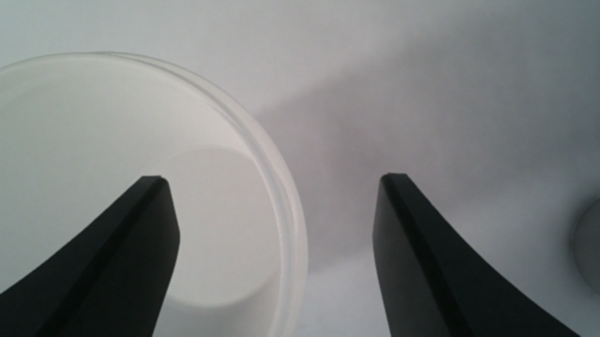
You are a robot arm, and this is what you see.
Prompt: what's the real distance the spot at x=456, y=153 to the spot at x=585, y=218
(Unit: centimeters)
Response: 7.3 centimeters.

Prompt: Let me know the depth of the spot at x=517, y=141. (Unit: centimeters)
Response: 23.9 centimeters.

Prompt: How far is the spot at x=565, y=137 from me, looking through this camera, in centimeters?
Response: 23.9 centimeters.

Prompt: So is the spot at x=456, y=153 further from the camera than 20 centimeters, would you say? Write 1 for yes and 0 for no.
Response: 1

